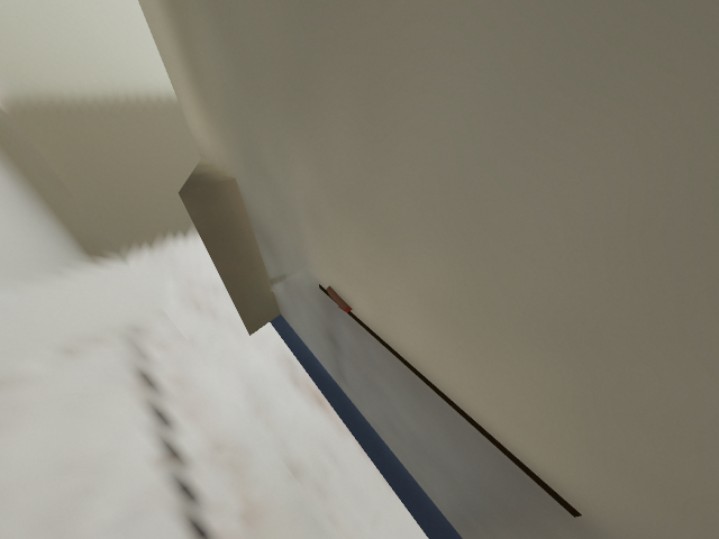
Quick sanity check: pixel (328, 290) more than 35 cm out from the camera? yes
